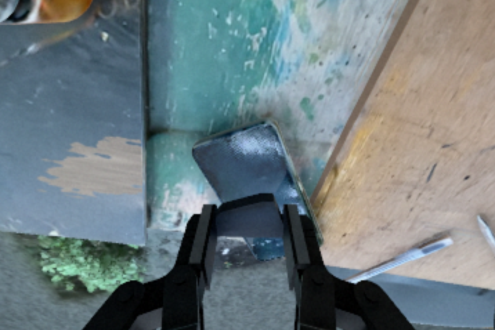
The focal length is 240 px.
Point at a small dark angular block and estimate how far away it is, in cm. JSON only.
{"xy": [262, 211], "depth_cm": 12.3}
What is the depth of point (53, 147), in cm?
19.5
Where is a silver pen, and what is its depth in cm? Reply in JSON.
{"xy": [394, 263], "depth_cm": 27.9}
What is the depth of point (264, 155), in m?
0.197
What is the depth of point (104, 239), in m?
0.254
